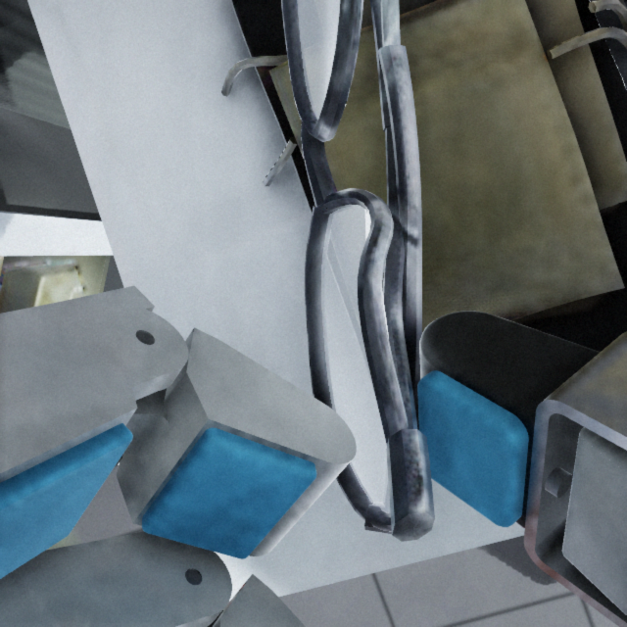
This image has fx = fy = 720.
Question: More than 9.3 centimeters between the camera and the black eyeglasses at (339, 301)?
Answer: yes

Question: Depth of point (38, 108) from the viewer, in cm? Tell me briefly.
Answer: Around 100.7 centimeters.

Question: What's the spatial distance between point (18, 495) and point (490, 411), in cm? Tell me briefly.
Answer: Best guess: 6.0 centimeters.

